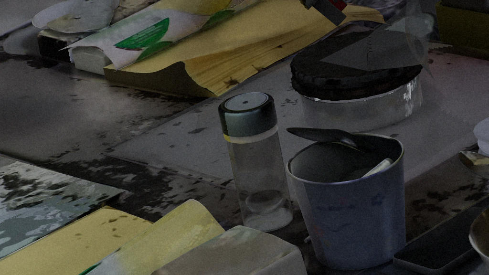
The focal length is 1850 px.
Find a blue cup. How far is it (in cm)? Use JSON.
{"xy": [358, 219], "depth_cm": 235.4}
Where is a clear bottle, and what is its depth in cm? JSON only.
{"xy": [265, 182], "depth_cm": 251.5}
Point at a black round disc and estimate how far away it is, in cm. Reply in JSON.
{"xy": [324, 74], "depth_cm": 280.4}
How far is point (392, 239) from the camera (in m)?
2.390
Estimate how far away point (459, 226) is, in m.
2.383
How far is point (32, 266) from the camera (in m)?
2.548
